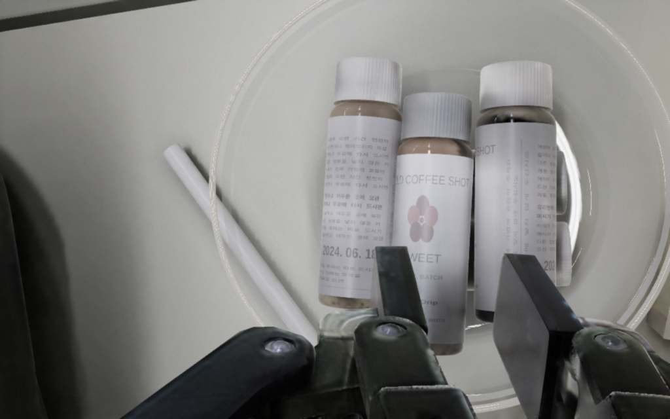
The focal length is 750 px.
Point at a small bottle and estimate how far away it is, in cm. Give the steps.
Pixel: (368, 94)
Endpoints: (324, 181), (395, 185)
Size in the image = √((395 − 324)² + (185 − 181)²) = 71 px
Actual size ≈ 2.2 cm
Distance from the camera = focal length × actual size / size in the image = 750 × 2.2 / 71 = 23.2 cm
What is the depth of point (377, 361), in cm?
11.4
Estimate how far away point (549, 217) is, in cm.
21.9
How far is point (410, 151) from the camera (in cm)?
22.6
